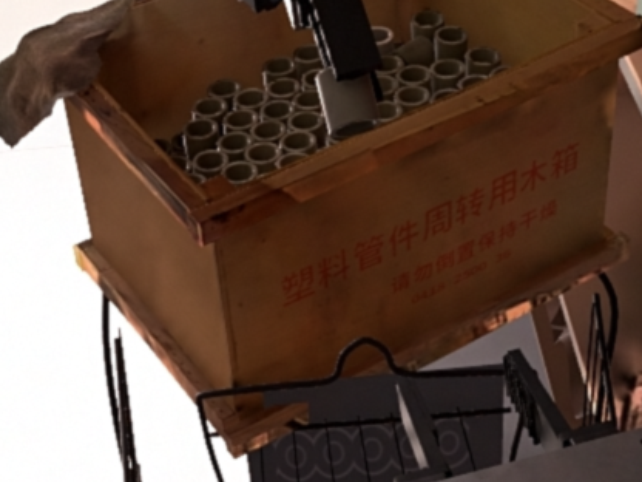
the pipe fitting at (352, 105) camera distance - 87.2 cm
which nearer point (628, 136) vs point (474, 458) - point (474, 458)
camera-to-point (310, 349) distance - 118.6 cm
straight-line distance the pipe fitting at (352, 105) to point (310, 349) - 35.8 cm
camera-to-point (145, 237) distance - 120.9 cm
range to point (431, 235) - 119.0 cm
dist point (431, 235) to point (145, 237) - 23.8 cm
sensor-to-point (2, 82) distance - 124.5 cm
